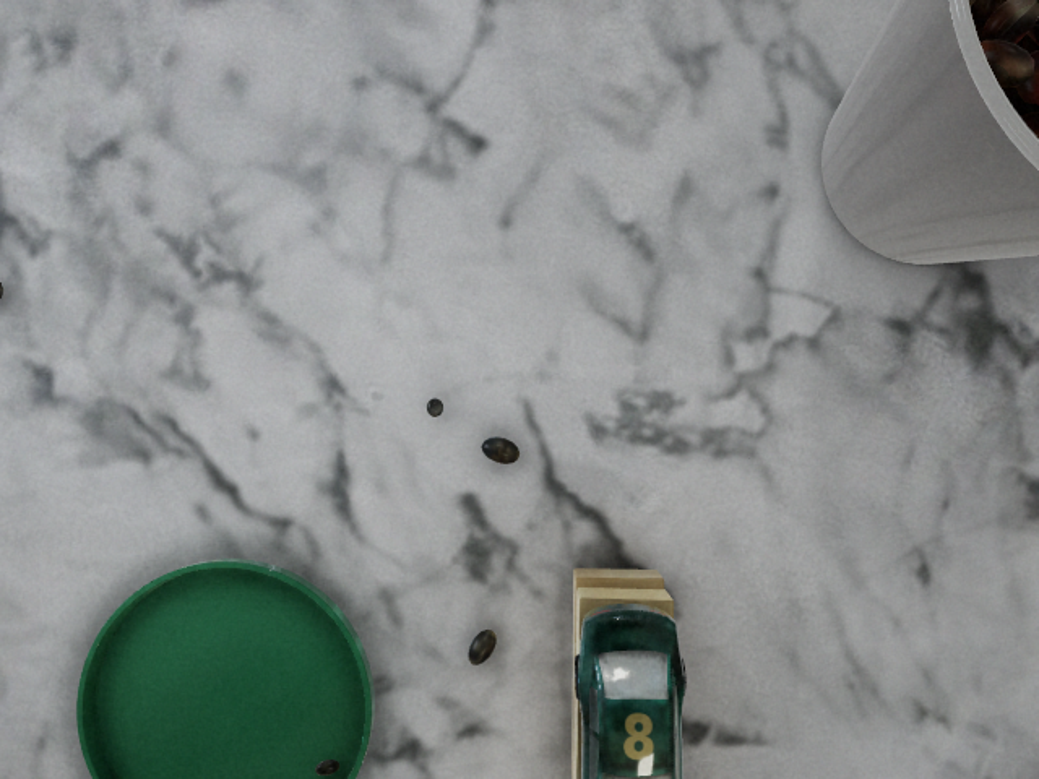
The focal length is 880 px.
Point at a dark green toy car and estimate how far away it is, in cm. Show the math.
Pixel: (619, 698)
Edge pixels: (574, 691), (684, 691)
Size in the image = 684 − 574 = 110 px
Real size ≈ 2.7 cm
Distance = focal length × real size ÷ size in the image = 880 × 2.7 ÷ 110 = 21.6 cm
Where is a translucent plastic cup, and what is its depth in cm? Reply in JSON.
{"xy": [965, 177], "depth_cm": 17.4}
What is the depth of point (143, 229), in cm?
26.9
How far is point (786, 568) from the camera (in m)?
0.263
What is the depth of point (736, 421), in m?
0.264
